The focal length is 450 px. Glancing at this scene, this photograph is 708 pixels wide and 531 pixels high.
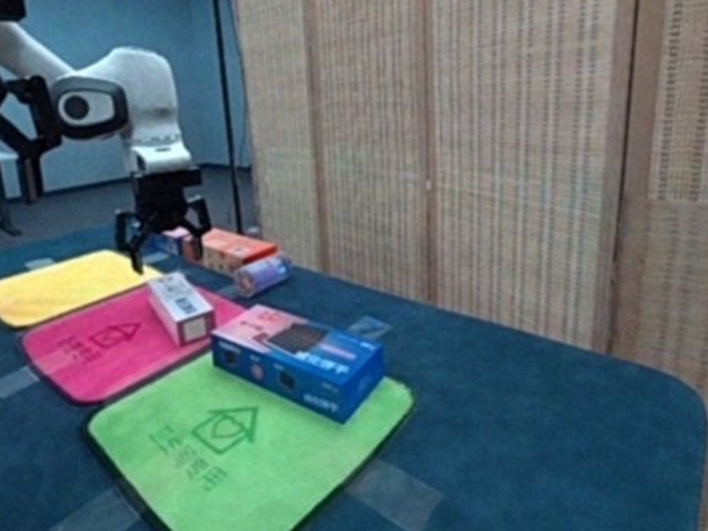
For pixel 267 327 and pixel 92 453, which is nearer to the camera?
pixel 92 453

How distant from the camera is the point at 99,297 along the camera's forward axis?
81.4cm

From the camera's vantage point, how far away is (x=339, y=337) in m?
0.600

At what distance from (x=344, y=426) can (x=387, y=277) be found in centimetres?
98.2

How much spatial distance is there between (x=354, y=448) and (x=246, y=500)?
11.7 centimetres

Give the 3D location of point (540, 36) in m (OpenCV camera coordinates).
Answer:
(0.358, -0.474, 0.880)

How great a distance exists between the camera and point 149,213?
2.119ft

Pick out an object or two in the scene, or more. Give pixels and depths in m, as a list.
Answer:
- green cloth (239, 437): 0.508 m
- pink cloth (129, 339): 0.681 m
- yellow cloth (76, 276): 0.908 m
- toothpaste box (167, 291): 0.732 m

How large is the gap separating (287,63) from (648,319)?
1319 mm

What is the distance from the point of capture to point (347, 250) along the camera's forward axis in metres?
1.601

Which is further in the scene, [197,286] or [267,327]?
[197,286]

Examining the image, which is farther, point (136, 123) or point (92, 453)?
point (136, 123)

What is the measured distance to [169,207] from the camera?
66.3cm

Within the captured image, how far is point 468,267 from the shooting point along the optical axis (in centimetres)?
122.3

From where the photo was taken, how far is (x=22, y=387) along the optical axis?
1.895 feet

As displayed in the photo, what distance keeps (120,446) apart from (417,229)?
99.6 centimetres

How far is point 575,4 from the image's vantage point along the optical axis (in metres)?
0.810

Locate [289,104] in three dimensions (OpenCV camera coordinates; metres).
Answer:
(-0.281, -0.635, 1.609)
